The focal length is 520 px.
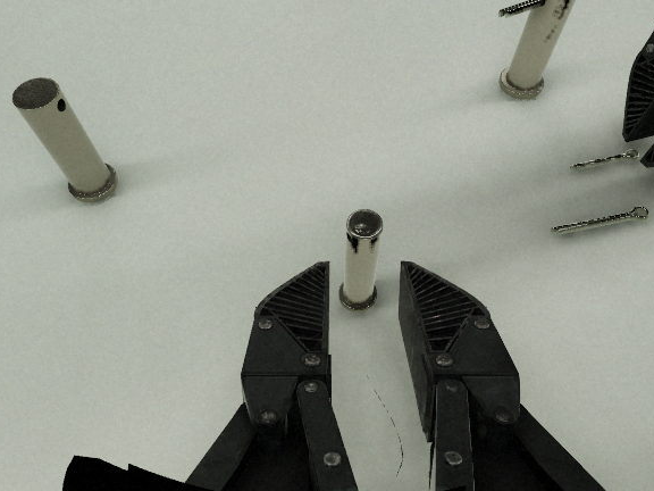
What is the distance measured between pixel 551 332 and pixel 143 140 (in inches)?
9.34

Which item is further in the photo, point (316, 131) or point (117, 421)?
point (316, 131)

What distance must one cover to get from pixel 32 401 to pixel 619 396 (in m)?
0.252

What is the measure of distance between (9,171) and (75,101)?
5.7cm

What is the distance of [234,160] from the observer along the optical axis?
0.288 metres

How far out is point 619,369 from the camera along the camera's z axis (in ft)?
0.746

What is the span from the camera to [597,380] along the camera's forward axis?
0.225 m

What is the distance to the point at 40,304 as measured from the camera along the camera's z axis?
0.805ft

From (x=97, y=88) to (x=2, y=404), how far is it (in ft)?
0.620

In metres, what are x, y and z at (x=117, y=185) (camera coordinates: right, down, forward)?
(-0.113, -0.032, 0.280)

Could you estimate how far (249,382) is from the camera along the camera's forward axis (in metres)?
0.141

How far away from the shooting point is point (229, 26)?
34.5 cm

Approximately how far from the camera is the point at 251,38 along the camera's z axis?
33.9cm

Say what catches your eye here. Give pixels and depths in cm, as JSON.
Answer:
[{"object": "short silver cotter pin", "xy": [577, 166], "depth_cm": 28.0}, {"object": "thin silver metal pin", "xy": [358, 250], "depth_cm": 19.5}, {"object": "thick silver metal pin", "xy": [69, 135], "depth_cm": 23.7}, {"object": "long silver cotter pin", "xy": [573, 227], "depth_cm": 25.9}]

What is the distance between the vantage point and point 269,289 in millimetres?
248

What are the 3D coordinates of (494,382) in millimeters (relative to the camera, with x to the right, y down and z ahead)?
(45, 37, 140)

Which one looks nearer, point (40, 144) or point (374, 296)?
point (374, 296)

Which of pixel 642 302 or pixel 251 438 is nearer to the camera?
pixel 251 438
